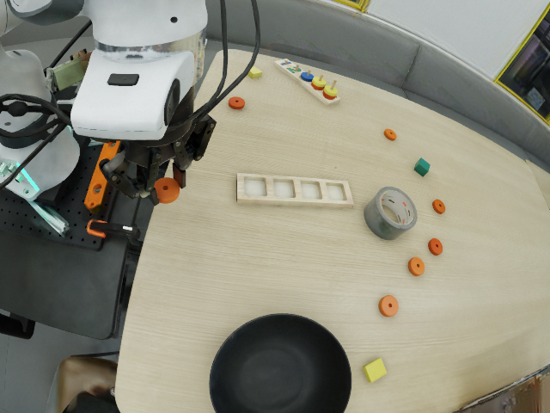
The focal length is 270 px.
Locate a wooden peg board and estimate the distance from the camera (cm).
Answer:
[285, 69], 70.0 cm

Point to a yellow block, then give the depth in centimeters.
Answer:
[374,372], 34.3 centimeters

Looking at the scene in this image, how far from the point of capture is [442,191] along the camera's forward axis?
616mm

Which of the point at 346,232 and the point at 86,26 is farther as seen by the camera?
the point at 86,26

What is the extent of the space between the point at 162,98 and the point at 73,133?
0.482 meters

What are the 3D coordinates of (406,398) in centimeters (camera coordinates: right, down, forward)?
(21.5, 31.3, 33.5)

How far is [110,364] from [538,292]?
117.9 centimetres

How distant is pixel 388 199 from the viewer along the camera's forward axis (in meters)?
0.516

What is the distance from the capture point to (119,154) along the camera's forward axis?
23.8 centimetres

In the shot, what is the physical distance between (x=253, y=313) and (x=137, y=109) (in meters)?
0.311

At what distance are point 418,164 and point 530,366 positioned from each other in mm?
635

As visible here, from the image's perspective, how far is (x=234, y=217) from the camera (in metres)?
0.440

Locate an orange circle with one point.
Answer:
(168, 189)

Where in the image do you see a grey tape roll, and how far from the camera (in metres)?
(410, 218), 0.481 metres

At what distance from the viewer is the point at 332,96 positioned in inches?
26.03

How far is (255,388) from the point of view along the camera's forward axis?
0.308m

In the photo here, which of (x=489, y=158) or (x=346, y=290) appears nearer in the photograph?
(x=346, y=290)

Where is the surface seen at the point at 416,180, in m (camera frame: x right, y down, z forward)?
(0.344, -0.064, 0.608)

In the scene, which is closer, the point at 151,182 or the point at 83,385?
the point at 151,182

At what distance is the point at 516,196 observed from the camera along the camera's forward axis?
751 mm

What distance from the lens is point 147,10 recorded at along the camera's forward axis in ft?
0.398
